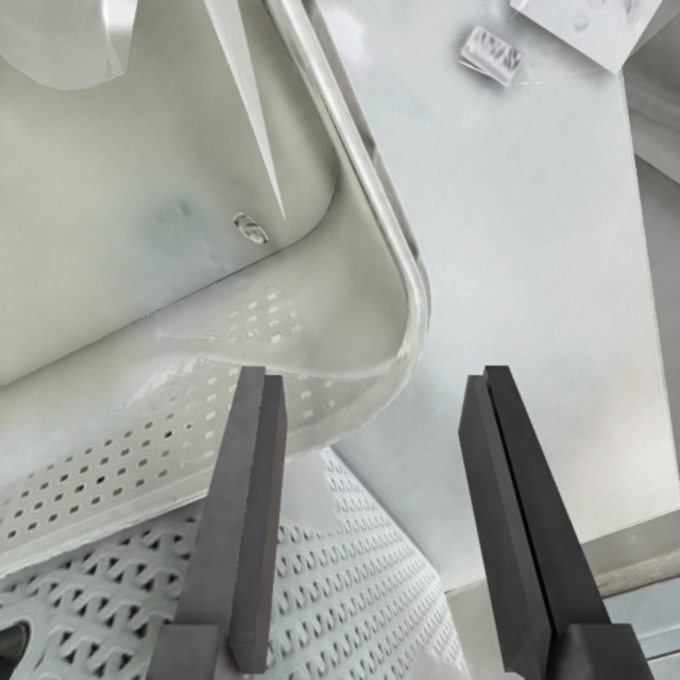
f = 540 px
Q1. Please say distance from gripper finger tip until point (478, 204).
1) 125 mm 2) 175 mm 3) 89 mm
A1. 2

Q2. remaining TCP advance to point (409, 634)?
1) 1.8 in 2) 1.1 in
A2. 1

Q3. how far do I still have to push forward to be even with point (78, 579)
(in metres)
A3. 0.015 m

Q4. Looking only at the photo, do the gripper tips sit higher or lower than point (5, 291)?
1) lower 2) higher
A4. 1

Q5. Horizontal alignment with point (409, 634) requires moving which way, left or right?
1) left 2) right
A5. 2

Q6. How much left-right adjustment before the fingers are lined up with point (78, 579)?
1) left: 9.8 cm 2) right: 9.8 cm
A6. 1

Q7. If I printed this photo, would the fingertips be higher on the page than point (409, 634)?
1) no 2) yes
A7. 2

